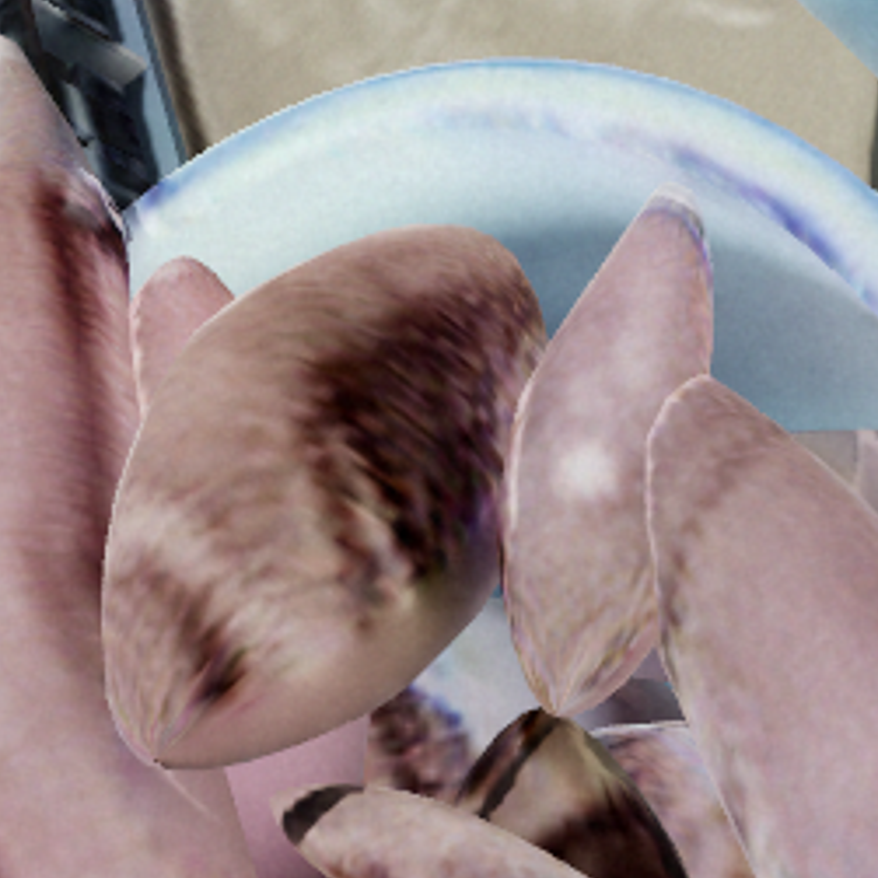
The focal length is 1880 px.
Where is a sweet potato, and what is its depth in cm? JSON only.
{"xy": [260, 533], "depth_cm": 19.2}
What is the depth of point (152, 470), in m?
0.193
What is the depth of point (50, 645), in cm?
20.4
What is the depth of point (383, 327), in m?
0.214
